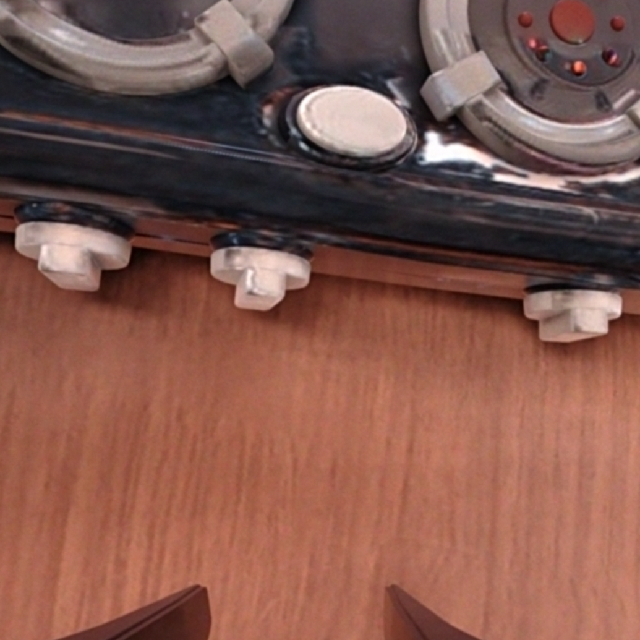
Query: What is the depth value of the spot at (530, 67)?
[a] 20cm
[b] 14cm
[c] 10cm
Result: b
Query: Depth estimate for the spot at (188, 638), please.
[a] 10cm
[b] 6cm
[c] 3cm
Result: a
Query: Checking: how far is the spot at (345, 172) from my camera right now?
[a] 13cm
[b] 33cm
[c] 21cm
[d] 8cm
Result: a
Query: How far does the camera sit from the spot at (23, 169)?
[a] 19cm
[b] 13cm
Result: b
